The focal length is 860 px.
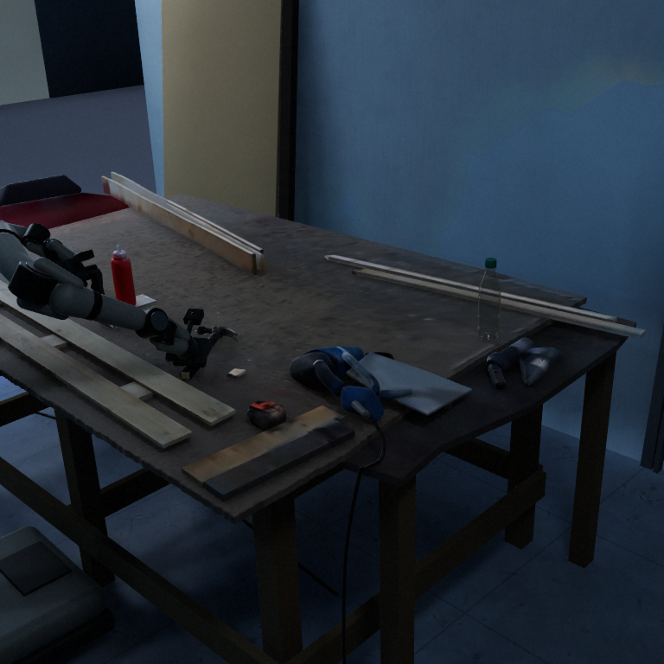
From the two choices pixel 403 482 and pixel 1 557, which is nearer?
pixel 403 482

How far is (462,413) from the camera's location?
201.3 centimetres

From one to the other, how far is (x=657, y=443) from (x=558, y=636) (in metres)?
1.039

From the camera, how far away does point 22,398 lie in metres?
3.368

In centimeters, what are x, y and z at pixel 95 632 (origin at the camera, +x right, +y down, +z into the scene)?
(-66.6, 84.6, 243.4)

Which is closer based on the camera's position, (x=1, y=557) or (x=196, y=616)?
(x=196, y=616)

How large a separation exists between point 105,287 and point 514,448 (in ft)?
4.630

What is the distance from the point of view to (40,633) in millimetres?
2314

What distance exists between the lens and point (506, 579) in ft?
8.924

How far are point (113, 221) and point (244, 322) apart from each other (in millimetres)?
1261

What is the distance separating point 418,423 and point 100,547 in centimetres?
110.8

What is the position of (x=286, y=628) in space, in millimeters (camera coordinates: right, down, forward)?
(-106, 695, 2024)

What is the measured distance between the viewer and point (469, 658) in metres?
2.423

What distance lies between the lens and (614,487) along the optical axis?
3166 millimetres

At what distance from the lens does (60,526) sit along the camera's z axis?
268.7 centimetres

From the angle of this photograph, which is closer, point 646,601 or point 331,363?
point 331,363

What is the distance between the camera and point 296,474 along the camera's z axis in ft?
5.794
